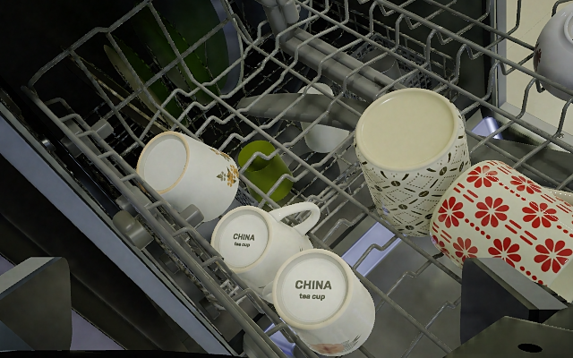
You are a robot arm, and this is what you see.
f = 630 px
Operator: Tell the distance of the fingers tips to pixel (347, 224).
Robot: 14.9 in
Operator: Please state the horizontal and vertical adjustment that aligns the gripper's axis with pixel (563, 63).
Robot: right 9.0 in / up 2.9 in
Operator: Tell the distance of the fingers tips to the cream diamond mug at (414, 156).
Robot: 12.3 in
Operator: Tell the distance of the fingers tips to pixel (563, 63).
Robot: 17.7 in
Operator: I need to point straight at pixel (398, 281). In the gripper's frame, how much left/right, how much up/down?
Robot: right 3.5 in / down 3.5 in
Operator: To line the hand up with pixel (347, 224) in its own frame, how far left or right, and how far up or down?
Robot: right 2.2 in / down 2.2 in
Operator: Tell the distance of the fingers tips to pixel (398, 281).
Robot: 13.4 in
